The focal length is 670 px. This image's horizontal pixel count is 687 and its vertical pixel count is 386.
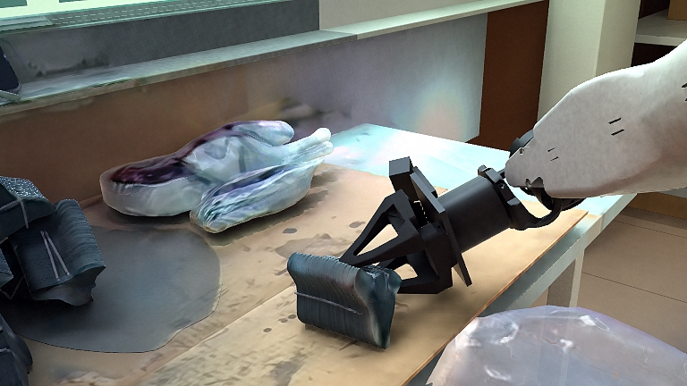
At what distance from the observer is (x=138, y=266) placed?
2.459ft

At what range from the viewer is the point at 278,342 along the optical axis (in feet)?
1.976

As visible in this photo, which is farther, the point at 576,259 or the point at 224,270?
the point at 576,259

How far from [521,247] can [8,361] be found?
52.4 cm

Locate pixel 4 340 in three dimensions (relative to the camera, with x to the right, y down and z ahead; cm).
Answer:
(-27.3, 11.9, 53.8)

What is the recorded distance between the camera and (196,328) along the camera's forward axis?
63.6 cm

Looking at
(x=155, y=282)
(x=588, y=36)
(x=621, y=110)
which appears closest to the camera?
(x=621, y=110)

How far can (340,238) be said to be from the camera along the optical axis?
2.677 feet

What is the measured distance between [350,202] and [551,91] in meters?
1.471

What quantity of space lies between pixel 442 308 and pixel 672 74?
0.972 ft

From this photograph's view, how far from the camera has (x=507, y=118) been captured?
2.045m

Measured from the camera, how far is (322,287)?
0.592 m

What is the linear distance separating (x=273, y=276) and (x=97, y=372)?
214 mm

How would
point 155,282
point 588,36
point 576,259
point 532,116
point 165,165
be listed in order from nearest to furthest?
point 155,282, point 165,165, point 576,259, point 588,36, point 532,116

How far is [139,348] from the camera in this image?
0.604m

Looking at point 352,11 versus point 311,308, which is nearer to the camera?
point 311,308

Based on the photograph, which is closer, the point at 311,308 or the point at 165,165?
the point at 311,308

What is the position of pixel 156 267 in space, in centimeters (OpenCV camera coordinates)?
(-20.9, 8.4, 74.7)

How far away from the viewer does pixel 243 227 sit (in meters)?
0.847

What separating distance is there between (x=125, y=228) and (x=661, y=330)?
1.682m

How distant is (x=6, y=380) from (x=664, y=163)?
1.709 feet

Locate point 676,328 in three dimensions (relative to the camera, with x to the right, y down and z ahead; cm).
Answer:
(98.2, 39.9, 196.8)

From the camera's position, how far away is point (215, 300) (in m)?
0.680
